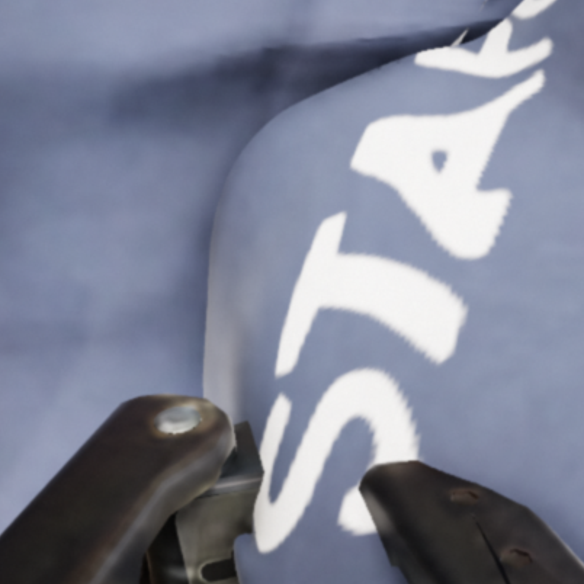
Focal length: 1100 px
Relative to the camera, the spot at (x=529, y=408) sits at a depth of four inches.
The distance between the camera and the spot at (x=32, y=115) comes out to six inches.
From the viewpoint of this photo, the spot at (x=542, y=299) is four inches away.
The offset in depth of the spot at (x=160, y=323) relative to the spot at (x=490, y=188) is two inches.
A straight line from the spot at (x=198, y=265) to the spot at (x=529, y=408) would be three inches long.
From the lens, the spot at (x=198, y=265) is about seven inches away.
The 3D distance between the spot at (x=32, y=115) and the spot at (x=542, y=299) comes to three inches.
